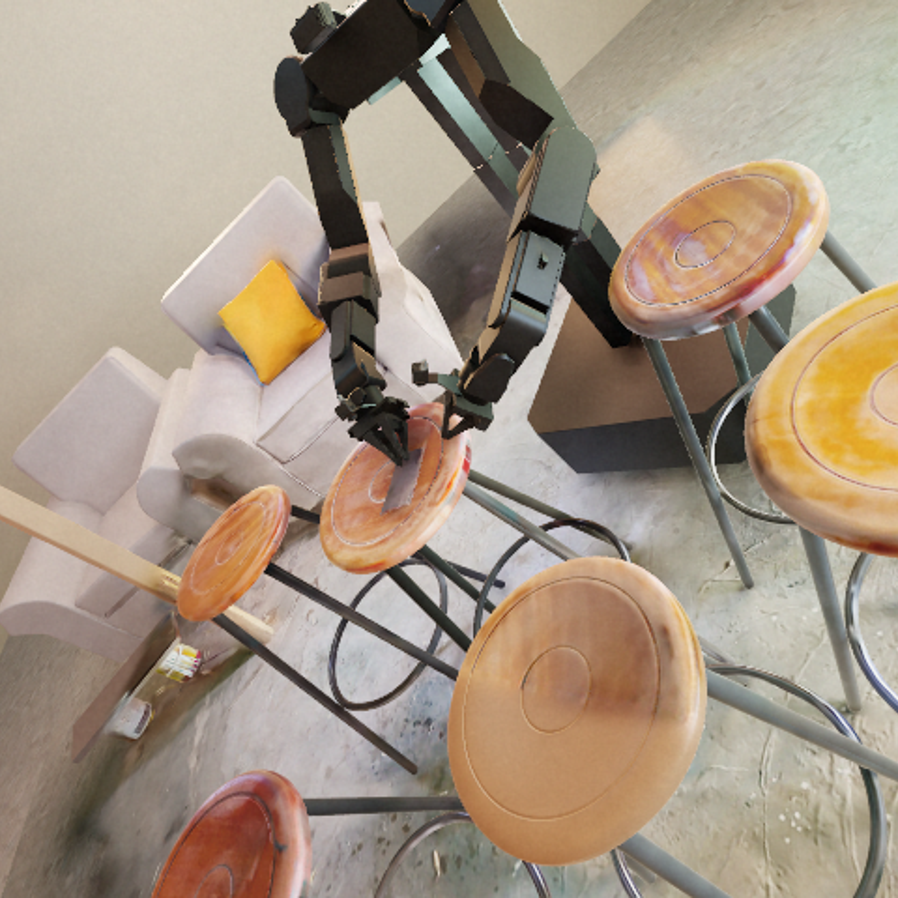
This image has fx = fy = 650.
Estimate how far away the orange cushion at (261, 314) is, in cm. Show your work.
True size ≈ 35.8 cm
Endpoints: (239, 292), (299, 354)
Size in the image = √((299 - 239)² + (354 - 292)²) = 86 px
Distance = focal length · true size / size in the image = 650 · 35.8 / 86 = 270.6 cm
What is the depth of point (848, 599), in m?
0.97
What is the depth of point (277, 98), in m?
1.29
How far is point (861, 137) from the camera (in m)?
1.99
